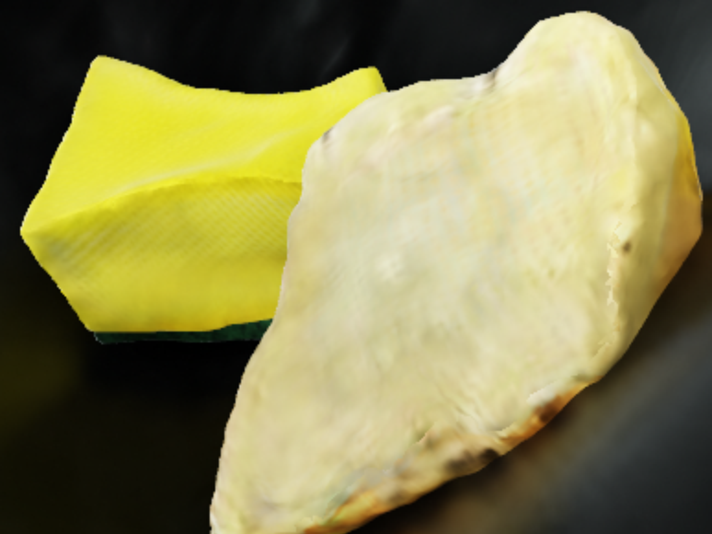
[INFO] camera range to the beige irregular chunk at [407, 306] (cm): 19.2
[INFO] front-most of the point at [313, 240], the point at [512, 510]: point at [512, 510]
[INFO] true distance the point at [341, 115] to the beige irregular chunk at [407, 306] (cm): 6.0
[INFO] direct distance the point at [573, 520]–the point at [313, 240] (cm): 6.5
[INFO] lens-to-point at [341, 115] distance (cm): 24.3
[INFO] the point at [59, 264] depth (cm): 25.0
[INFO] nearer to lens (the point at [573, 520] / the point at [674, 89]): point at [573, 520]
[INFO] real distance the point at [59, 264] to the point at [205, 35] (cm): 7.1
